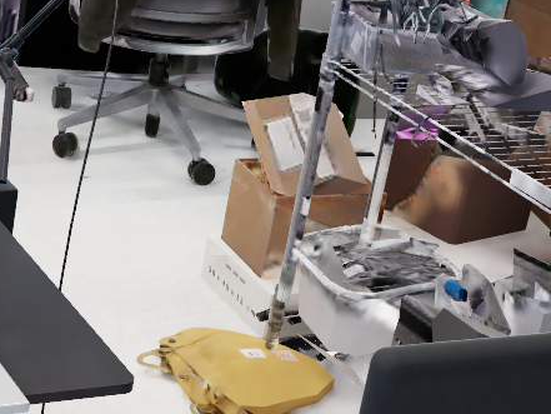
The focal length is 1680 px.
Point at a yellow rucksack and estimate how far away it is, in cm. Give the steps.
Pixel: (255, 379)
Edges: (162, 370), (325, 370)
Apparent span = 325 - 162 = 163 px
Physical span: about 36.6 cm
Distance from the camera = focal length * physical span / apparent span = 1680 * 36.6 / 163 = 377.2 cm
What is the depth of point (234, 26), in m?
4.648
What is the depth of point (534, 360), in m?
2.057
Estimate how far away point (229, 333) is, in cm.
382.3
